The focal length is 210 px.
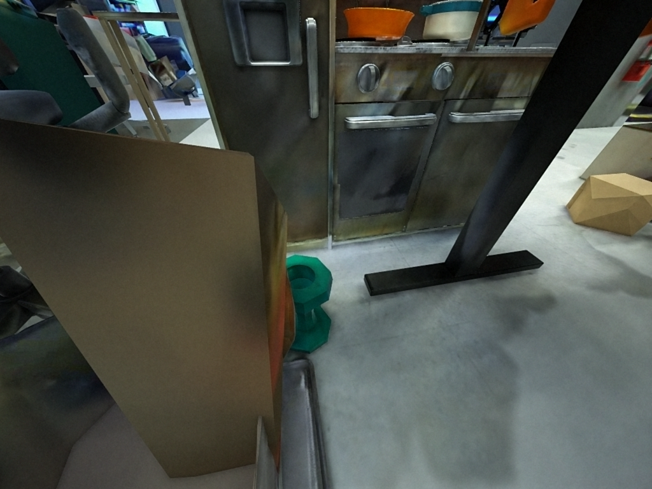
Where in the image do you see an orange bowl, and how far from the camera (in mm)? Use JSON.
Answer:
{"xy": [361, 21], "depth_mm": 456}

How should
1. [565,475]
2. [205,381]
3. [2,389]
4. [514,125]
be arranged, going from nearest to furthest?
[205,381], [2,389], [565,475], [514,125]

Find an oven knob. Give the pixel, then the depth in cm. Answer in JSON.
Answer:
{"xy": [367, 72], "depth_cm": 46.8}

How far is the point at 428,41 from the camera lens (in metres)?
0.524

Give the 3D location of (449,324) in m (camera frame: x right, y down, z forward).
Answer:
(0.339, 0.219, 0.573)

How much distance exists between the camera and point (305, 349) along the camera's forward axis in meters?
0.508

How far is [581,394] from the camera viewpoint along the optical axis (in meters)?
0.452

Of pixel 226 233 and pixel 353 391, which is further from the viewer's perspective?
pixel 353 391

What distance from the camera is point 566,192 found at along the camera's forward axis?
1147mm

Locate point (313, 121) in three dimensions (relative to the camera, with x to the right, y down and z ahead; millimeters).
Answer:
(-31, -305, 521)

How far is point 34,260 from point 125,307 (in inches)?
1.86

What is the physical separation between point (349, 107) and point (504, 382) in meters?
0.733

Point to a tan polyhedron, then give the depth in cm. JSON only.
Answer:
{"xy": [625, 202], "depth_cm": 79.4}

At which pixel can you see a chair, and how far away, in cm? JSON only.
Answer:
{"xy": [110, 77], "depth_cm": 39.8}

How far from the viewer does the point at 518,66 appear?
53.5cm

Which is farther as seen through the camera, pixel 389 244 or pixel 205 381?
pixel 389 244

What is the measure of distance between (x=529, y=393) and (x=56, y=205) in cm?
75.0

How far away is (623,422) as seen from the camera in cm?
41.7

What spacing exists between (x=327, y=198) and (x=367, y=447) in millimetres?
598

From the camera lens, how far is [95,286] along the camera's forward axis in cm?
12.1

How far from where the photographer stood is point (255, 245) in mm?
113

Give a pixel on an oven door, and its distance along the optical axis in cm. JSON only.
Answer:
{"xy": [370, 179], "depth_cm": 65.6}
